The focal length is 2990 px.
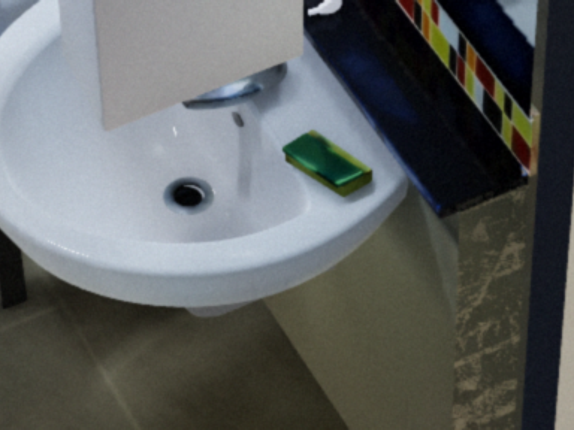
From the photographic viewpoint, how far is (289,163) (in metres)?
3.855

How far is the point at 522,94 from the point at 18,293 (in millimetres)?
1270

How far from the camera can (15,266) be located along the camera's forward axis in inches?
182.44

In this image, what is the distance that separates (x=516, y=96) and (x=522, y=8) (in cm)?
15.5

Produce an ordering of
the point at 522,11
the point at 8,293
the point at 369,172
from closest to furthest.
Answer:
the point at 522,11, the point at 369,172, the point at 8,293

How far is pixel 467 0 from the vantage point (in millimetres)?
3717

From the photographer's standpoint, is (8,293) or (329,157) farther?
(8,293)

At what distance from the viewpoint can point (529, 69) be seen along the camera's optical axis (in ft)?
11.859

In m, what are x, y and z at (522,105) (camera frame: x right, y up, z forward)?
(0.290, 0.135, 3.678)

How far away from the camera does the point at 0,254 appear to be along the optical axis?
4.597 metres

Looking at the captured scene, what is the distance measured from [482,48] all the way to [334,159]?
24.7 centimetres

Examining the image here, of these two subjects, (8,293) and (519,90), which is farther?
(8,293)

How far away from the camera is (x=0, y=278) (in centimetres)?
463.7

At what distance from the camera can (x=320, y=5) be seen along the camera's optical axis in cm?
392.6

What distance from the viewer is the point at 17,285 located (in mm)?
4668

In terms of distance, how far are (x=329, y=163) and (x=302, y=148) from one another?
0.142 ft

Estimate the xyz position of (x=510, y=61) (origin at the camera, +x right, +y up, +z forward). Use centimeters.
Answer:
(27.4, 18.8, 366.2)
